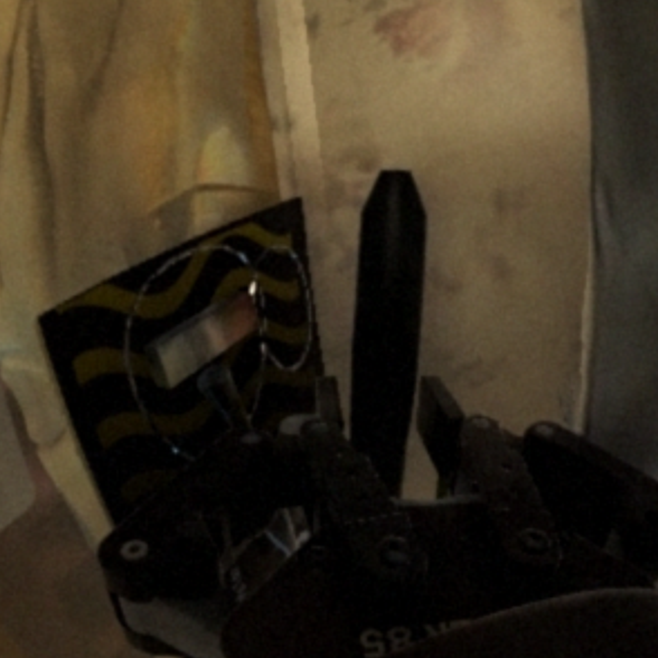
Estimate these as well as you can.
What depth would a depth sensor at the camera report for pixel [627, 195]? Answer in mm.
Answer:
88
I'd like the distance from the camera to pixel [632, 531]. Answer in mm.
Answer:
82
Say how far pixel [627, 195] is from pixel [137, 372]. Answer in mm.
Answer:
122
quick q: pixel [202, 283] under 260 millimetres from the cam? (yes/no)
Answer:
yes
